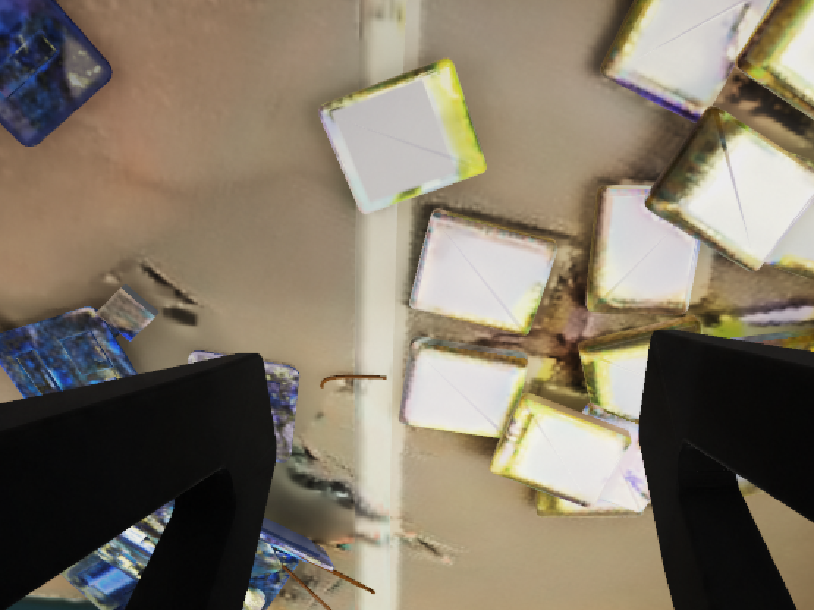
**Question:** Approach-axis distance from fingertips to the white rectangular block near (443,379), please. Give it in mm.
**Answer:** 91 millimeters

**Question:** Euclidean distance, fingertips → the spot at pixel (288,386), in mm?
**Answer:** 119 millimeters

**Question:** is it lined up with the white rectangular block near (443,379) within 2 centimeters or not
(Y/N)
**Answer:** N

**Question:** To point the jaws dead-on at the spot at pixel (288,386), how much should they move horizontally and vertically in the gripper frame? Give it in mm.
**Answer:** 49 millimeters left, 54 millimeters down

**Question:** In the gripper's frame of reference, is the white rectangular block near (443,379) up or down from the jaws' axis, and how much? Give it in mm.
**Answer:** 50 millimeters down

